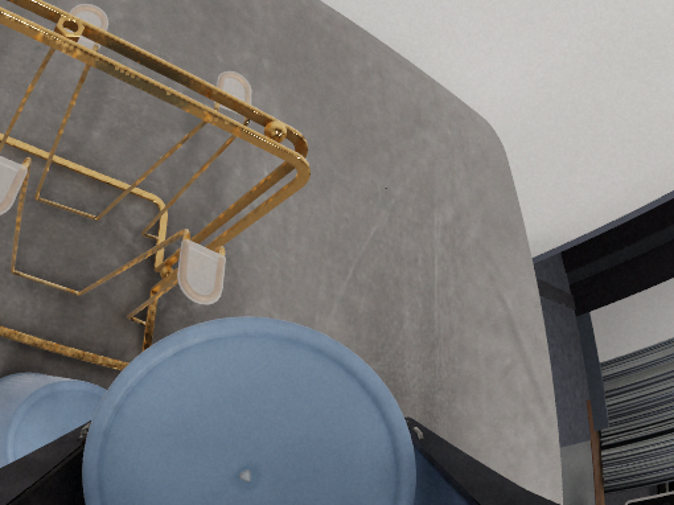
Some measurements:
Q1. Gripper needs to go left or right to reach the gold cup rack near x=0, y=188?
A1. Left.

Q2. how far forward must the claw go to be level with the gold cup rack
A rough figure will do.
A2. ~6 cm.

